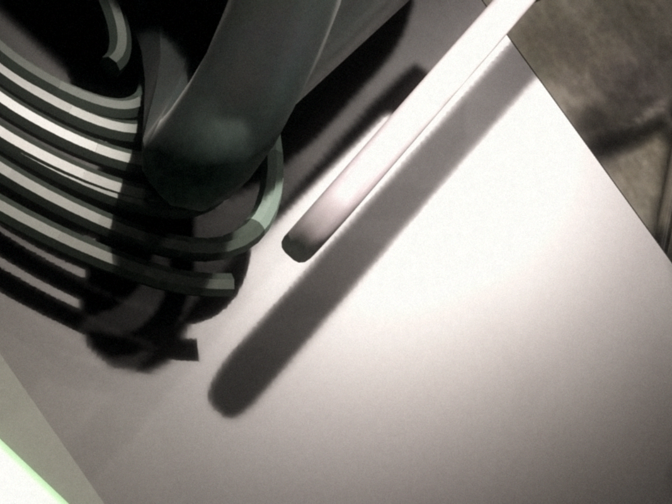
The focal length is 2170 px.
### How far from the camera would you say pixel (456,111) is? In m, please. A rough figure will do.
about 0.47 meters

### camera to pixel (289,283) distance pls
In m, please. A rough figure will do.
about 0.43 meters

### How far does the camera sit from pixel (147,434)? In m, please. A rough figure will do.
about 0.40 meters

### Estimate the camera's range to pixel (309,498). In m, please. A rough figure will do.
about 0.41 meters

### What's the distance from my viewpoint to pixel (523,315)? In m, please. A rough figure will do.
about 0.45 meters

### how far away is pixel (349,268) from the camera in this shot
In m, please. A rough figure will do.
about 0.44 meters

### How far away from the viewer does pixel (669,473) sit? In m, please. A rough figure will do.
about 0.45 meters

